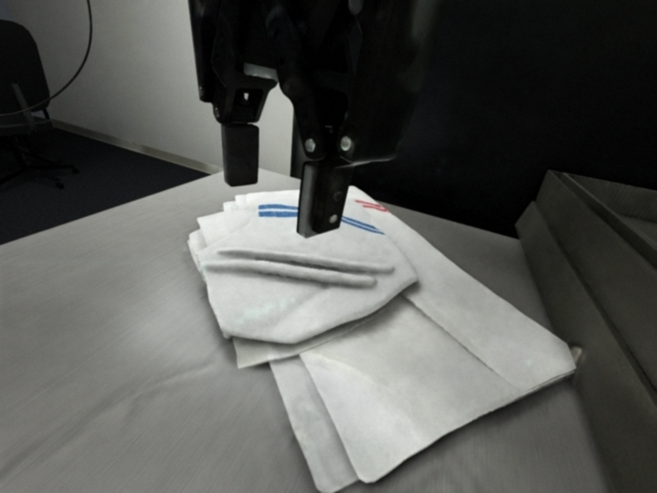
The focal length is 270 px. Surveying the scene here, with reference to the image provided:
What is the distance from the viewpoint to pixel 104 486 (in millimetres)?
123

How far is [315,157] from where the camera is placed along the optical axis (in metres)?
0.109

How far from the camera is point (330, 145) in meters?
0.111

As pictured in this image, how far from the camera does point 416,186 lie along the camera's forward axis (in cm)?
47.7

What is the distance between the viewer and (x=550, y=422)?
171 millimetres

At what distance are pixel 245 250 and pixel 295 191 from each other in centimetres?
18.6

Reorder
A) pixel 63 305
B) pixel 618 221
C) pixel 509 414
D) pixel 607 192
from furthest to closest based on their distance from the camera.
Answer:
pixel 607 192 > pixel 618 221 > pixel 63 305 > pixel 509 414

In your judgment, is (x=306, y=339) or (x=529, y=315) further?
(x=529, y=315)

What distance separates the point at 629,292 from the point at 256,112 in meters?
0.268

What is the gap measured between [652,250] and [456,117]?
29.5 cm

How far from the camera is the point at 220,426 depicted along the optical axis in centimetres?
14.8

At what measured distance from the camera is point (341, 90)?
113mm

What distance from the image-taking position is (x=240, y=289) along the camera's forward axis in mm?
209

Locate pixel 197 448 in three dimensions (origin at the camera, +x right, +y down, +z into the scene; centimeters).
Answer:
(-6.6, 10.2, 13.9)

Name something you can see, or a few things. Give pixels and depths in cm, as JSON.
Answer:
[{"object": "grey wooden tray", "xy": [636, 277], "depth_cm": 17.9}, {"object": "folded white towel", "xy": [426, 332], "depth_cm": 21.2}]

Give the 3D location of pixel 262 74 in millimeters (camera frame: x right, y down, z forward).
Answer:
(-31, -80, 127)

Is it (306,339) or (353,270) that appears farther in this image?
(353,270)

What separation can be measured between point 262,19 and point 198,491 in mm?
208
